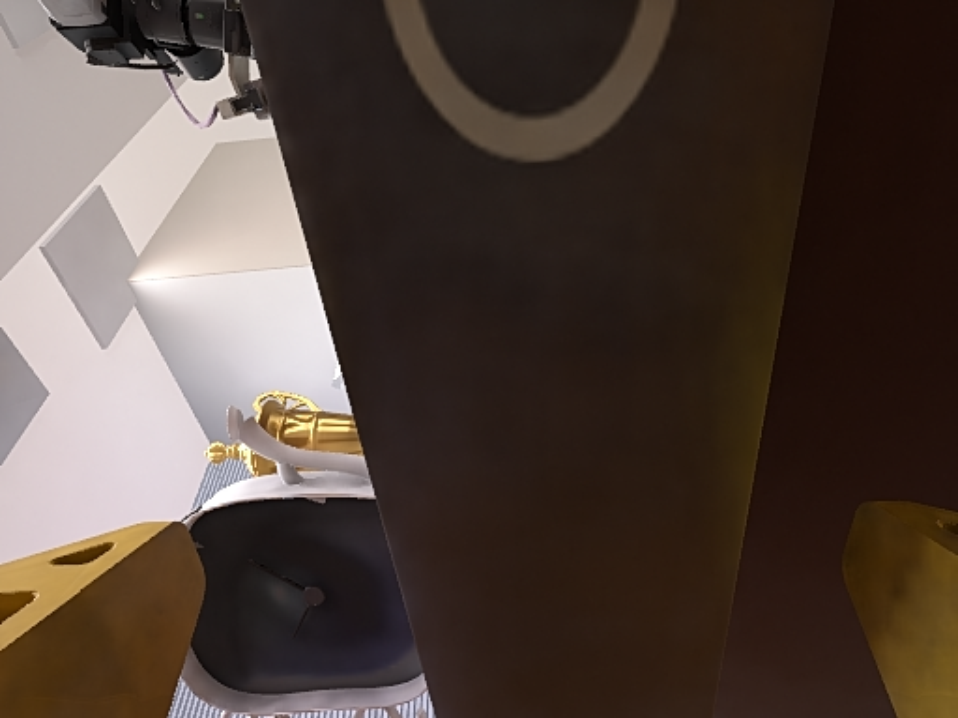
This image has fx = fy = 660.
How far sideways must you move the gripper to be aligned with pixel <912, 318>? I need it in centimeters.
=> 8.0 cm right
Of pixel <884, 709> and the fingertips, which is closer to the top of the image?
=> the fingertips
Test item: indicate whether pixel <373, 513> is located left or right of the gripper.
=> left
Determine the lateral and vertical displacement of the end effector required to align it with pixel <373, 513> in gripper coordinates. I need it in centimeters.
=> 8.1 cm left / 23.7 cm down
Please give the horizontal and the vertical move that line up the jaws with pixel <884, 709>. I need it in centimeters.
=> 16.7 cm right / 20.5 cm down
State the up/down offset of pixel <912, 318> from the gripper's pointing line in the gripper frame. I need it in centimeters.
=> 1.1 cm up
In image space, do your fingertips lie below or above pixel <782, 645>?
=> above
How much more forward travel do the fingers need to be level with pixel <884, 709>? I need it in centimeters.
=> 10.4 cm
